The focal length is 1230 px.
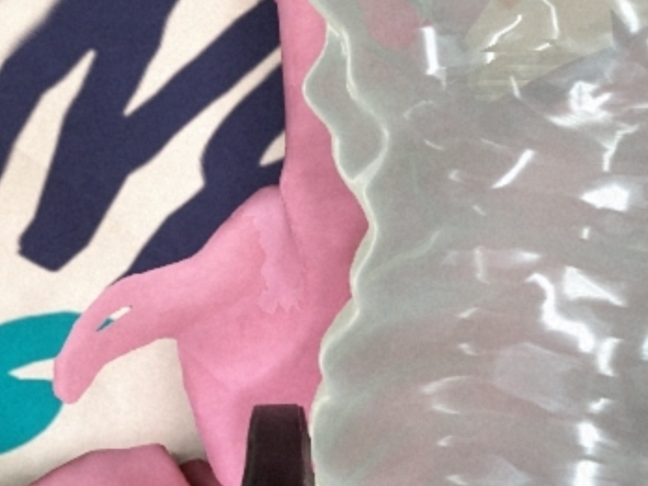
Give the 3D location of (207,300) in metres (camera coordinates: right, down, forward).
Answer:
(-0.019, 0.010, 0.204)

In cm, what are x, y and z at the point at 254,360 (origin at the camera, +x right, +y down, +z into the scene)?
(-1.2, 2.0, 20.6)

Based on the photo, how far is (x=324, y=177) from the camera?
6.84 inches

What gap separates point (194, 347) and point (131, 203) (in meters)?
0.041

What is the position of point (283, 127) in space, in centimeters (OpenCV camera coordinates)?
(-0.6, -1.7, 18.4)

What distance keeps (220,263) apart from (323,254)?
0.022 metres

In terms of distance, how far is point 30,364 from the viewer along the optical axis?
0.209m

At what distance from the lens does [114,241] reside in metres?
0.190

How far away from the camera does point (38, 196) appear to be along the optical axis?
0.582 ft

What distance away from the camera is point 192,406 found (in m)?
0.225

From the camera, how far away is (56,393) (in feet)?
0.705

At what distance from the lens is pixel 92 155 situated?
17.6cm

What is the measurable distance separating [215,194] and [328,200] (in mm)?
21

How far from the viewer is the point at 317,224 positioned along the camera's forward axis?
0.179m

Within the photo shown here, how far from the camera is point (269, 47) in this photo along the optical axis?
0.173 meters

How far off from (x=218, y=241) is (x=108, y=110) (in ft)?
0.102
